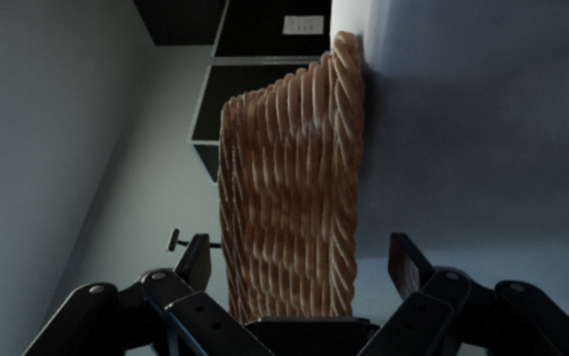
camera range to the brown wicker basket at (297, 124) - 13.7 centimeters
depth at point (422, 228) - 22.5 centimeters
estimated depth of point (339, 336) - 9.1 centimeters
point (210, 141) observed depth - 204.4 centimeters
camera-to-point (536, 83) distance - 11.0 centimeters
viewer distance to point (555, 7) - 8.9 centimeters
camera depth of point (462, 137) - 13.8 centimeters
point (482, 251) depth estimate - 24.3 centimeters
